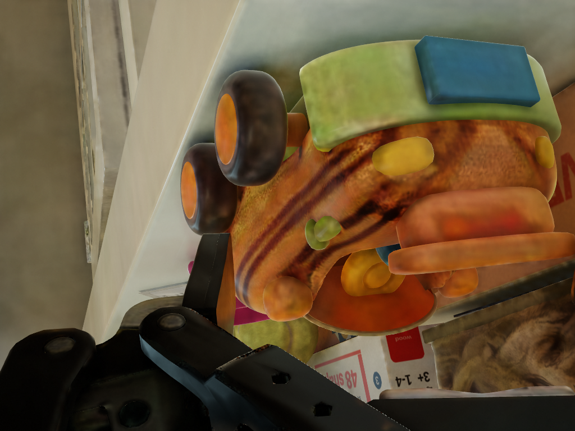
**Estimate how far the orange toy car @ (358,255) lies from the spot at pixel (314,267) in the physical scene. Answer in cm.**
1.9 cm.

**Estimate how far the spot at pixel (25,122) lies from the spot at pixel (190,353) in the physical scene. Answer in cm.**
100.2 cm.

**Estimate how far the spot at pixel (91,336) lies from the spot at pixel (387,177) in the physical scene. Answer in cm.**
7.1 cm.

**Estimate how far the spot at pixel (208,307) lies from the spot at pixel (95,90) in the physical scene. Answer in cm.**
42.6 cm.

**Say how much deeper the orange toy car @ (358,255) sits than the spot at pixel (91,336). Answer in cm.**
7.9 cm.

**How much farther into the scene does the spot at pixel (25,122) lie than the spot at pixel (208,307)? Answer in cm.**
88.4 cm.

